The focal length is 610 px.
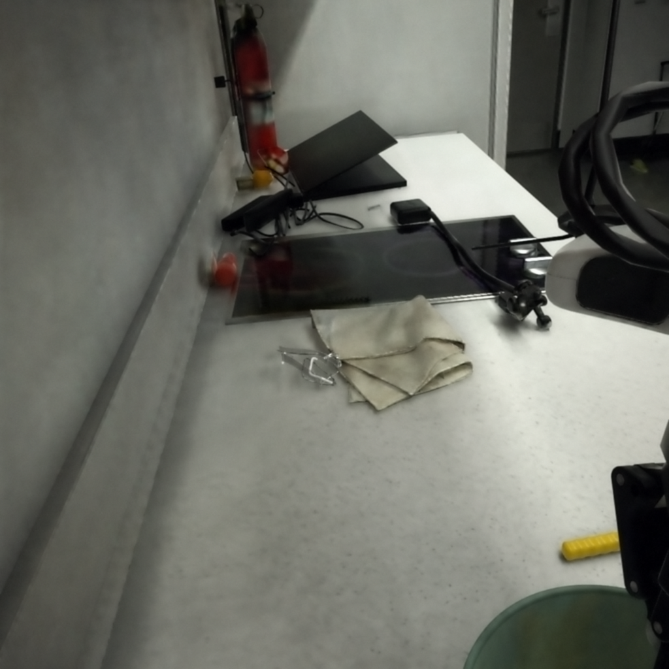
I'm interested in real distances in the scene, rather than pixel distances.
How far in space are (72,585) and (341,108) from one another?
1.581 metres

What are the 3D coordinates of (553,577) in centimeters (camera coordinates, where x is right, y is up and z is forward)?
(16.4, -18.2, 45.8)

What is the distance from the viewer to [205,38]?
52.84 inches

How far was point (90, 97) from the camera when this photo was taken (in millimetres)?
593

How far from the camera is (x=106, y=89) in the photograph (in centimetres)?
64.2

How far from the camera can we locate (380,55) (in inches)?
66.59

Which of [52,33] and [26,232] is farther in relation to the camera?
[52,33]

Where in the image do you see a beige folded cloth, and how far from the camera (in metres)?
(436, 358), 0.688 metres

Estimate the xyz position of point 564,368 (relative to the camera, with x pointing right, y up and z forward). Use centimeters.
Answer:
(26.0, -3.8, 69.0)

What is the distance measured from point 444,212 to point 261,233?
34.9cm

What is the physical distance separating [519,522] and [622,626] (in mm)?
155

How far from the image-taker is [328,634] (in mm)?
433

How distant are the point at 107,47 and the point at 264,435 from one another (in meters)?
0.450

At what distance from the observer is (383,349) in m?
0.730

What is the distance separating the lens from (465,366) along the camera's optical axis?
70.2 centimetres

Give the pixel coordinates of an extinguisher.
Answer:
(254, 103)

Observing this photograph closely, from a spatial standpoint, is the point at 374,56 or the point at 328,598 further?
the point at 374,56

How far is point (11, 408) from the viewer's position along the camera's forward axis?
0.394 meters

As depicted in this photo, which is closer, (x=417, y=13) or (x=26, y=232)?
(x=26, y=232)
